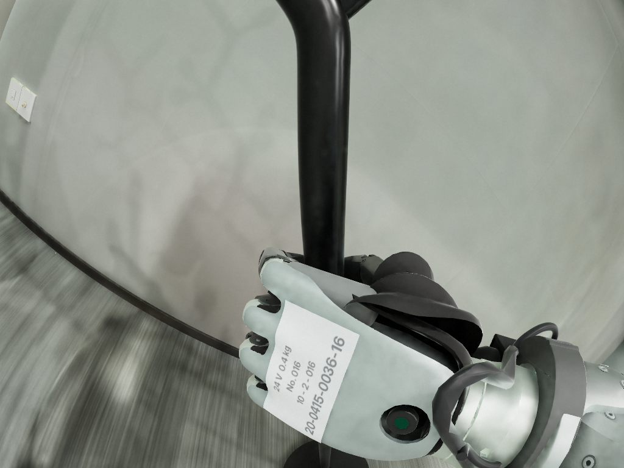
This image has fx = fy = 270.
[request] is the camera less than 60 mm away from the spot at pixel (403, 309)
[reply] no
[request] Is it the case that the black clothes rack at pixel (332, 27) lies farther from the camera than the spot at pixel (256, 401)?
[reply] no
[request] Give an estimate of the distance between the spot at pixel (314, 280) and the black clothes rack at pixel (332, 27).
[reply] It comes to 94 mm.
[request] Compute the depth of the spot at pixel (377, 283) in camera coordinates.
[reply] I'd say 90 mm.
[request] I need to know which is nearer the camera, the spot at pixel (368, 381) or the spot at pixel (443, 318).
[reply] Closer: the spot at pixel (368, 381)
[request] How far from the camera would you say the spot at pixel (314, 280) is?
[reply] Close to 96 mm.
